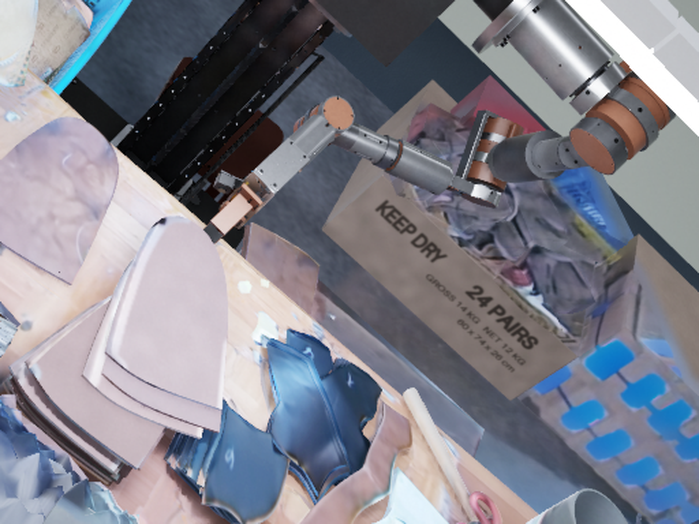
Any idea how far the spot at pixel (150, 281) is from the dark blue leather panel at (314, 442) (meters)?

The distance is about 0.31 m.

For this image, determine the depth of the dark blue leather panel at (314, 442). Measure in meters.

The dark blue leather panel at (314, 442) sits about 1.58 m away.

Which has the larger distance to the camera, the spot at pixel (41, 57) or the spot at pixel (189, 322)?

The spot at pixel (41, 57) is deeper.

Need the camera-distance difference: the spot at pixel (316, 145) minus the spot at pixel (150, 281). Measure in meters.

By about 0.23 m.

